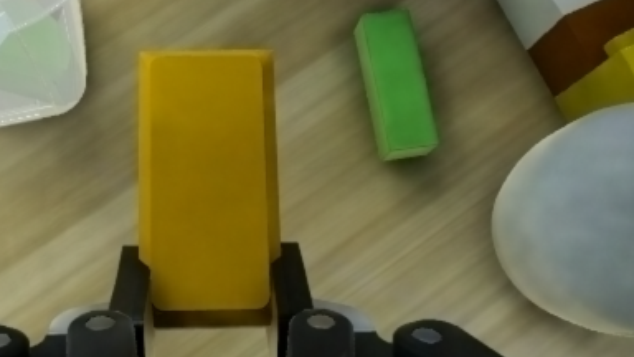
Looking at this photo, what's the depth of the surface at <380, 356>?
Roughly 160 millimetres.
How do the mustard-yellow block seen at <200, 258> and the small green block seen at <395, 111> compare, which is closer to the camera?
That would be the mustard-yellow block.
Report the depth value at the white jar seen at <629, 230>.
217 millimetres or so.
Give the depth of the surface at <435, 336> relative to the camera.
155 millimetres, roughly.
